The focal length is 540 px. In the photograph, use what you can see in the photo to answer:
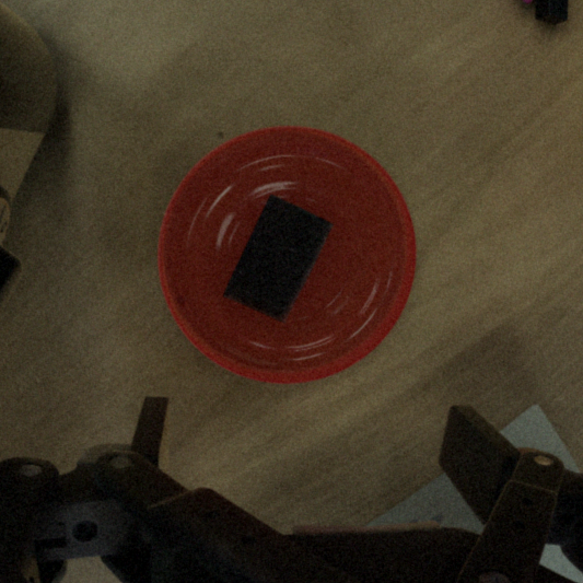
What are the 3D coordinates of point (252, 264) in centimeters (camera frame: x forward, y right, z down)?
(18.5, -1.4, -0.9)

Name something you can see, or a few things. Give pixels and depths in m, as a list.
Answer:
- red round lid (272, 231): 0.183 m

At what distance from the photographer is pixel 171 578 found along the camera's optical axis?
8.5 cm

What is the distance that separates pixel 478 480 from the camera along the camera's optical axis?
13.7 cm

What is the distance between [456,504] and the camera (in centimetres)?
20.7

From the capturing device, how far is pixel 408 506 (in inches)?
8.82

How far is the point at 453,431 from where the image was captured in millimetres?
158

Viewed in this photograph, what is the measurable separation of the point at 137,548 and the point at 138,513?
0.070 ft

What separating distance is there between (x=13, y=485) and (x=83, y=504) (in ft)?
0.050

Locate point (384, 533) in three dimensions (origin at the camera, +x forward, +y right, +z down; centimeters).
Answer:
(9.5, 1.9, 4.6)

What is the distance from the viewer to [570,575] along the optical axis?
0.186 m

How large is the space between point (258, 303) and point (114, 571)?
10.8 cm

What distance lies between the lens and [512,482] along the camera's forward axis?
0.101 m

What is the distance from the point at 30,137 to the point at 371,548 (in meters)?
0.151

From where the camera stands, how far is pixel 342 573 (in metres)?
0.073
